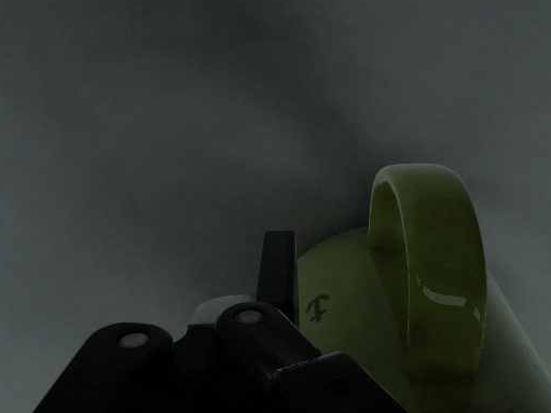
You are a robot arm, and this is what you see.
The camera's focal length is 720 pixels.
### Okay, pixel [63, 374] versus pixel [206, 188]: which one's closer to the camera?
pixel [63, 374]

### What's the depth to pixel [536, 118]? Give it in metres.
0.216

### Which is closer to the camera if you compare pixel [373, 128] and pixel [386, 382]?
pixel [386, 382]

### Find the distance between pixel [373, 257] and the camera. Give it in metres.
0.210

